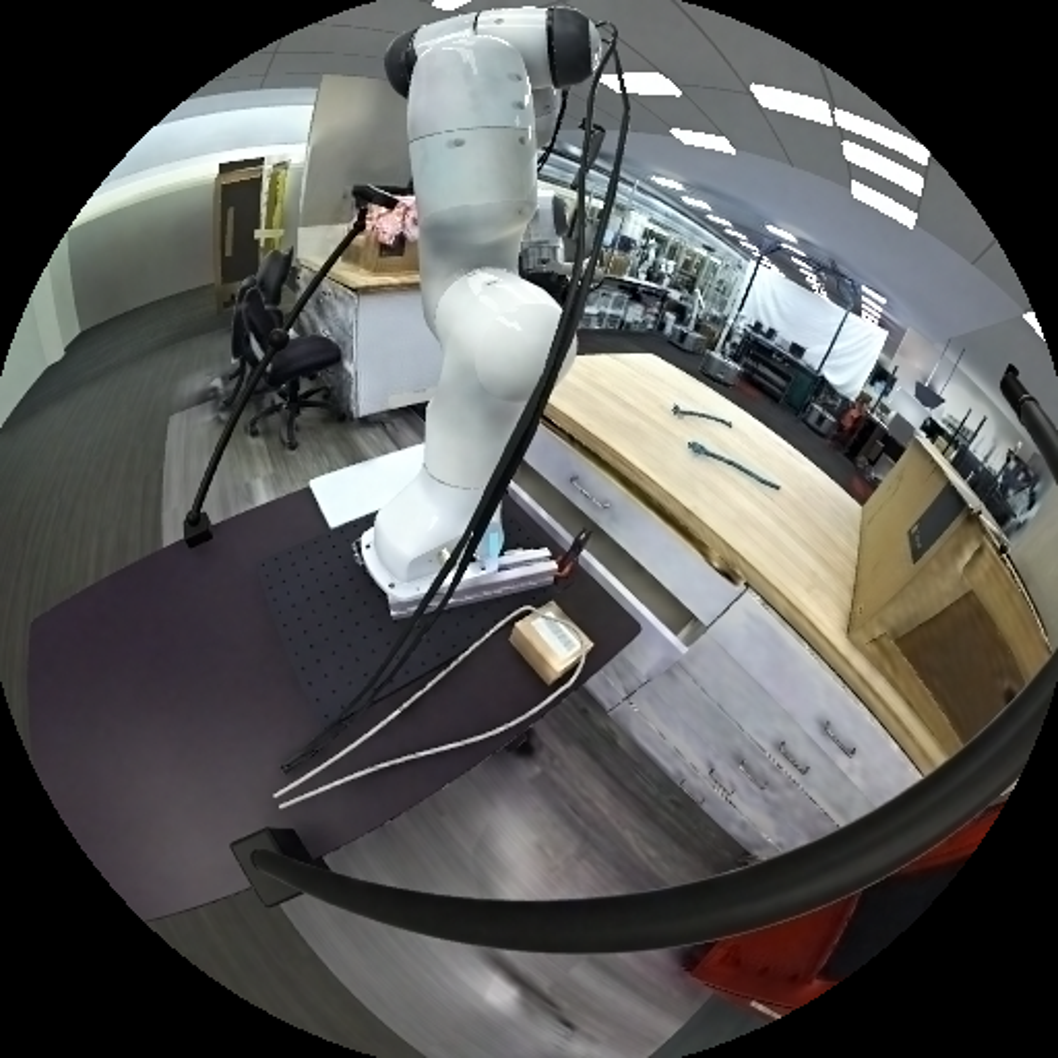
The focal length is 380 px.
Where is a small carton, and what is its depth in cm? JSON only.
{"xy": [550, 660], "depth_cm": 48.4}
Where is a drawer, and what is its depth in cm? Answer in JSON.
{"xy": [744, 825], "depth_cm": 75.9}
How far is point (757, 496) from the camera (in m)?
0.759
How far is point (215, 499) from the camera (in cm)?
142.2
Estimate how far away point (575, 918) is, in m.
0.090
